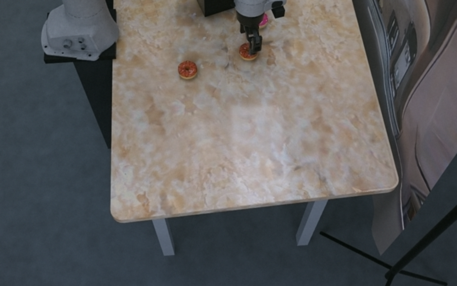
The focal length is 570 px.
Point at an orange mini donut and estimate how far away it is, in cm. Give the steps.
Position in the image: (186, 67)
Edge pixels: (178, 70), (197, 70)
Size in the image = 197 − 178 = 19 px
Physical size ≈ 5.3 cm
Distance from the camera = focal length × physical size / size in the image = 570 × 5.3 / 19 = 159.0 cm
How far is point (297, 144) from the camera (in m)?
1.528
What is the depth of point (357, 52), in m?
1.665
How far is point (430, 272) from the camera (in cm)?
212.2
